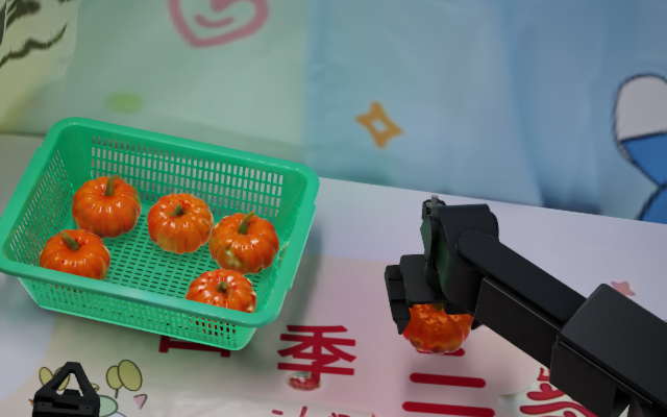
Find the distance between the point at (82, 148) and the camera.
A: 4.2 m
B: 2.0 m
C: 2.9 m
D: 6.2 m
B

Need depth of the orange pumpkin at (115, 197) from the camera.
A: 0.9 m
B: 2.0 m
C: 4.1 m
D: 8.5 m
B

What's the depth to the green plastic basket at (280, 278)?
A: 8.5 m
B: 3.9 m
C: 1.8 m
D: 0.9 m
C

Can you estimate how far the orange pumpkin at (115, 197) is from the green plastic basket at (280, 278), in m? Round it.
0.3 m

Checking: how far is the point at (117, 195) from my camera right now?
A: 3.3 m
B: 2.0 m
B

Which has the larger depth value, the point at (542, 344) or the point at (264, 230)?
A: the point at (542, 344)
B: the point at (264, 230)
B

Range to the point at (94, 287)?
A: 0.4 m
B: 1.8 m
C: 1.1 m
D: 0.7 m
B

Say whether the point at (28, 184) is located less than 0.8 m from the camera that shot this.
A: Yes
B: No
B

